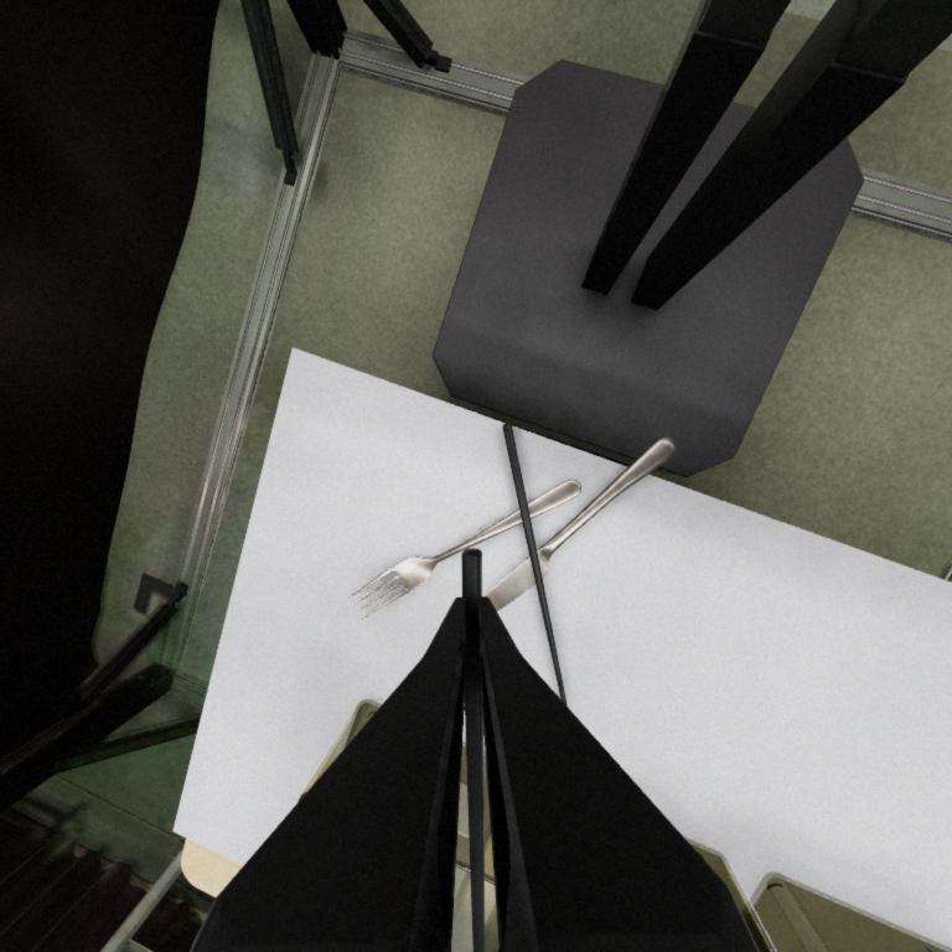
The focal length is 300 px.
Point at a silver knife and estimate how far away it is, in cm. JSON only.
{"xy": [646, 465], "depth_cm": 21.4}
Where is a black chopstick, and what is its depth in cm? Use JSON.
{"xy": [527, 516], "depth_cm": 22.2}
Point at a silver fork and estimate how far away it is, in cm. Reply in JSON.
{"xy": [420, 567], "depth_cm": 24.7}
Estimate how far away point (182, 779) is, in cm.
109.9
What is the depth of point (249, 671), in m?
0.28
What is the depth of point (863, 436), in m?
0.76
